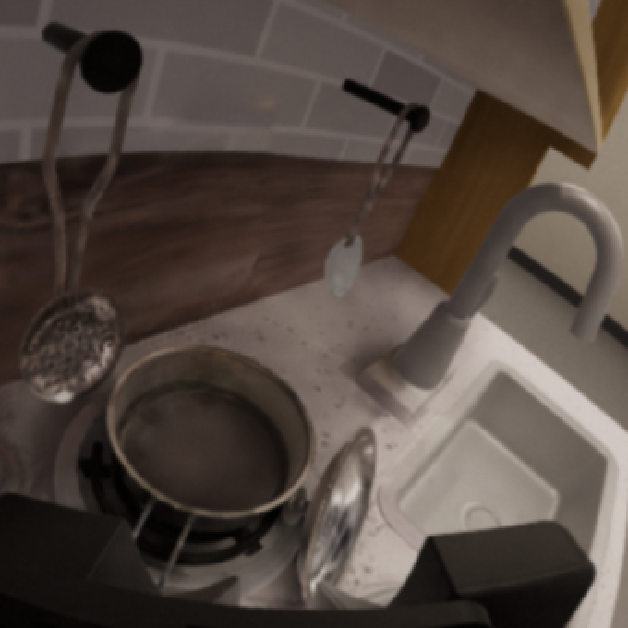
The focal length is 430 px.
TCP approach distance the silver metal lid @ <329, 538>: 57 millimetres.
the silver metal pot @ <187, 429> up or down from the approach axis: Up.
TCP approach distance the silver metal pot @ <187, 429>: 86 millimetres.
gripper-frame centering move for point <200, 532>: Left 36 millimetres, then down 10 millimetres.
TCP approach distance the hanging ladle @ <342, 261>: 210 millimetres.
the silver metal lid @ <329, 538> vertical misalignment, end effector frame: Down 30 millimetres.
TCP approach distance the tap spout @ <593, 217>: 115 millimetres.
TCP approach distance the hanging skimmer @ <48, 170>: 8 millimetres.
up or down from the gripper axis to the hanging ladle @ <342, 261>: Up.
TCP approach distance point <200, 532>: 38 millimetres.
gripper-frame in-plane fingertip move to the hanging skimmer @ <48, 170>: Left 66 millimetres, then up 141 millimetres.
